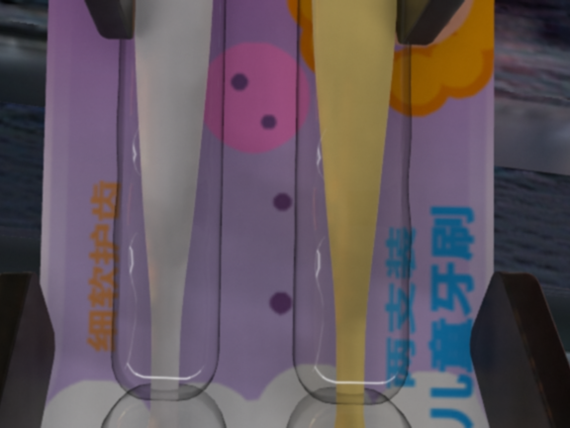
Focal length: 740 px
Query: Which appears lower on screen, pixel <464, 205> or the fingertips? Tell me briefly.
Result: The fingertips are lower in the 2D image.
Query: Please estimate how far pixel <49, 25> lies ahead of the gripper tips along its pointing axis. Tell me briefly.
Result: 41 mm more.
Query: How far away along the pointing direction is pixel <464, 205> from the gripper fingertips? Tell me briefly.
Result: Looks like 14 mm.
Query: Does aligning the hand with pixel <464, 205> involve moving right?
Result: Yes.
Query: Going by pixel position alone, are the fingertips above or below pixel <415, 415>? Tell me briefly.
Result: In the camera image, the fingertips are above pixel <415, 415>.
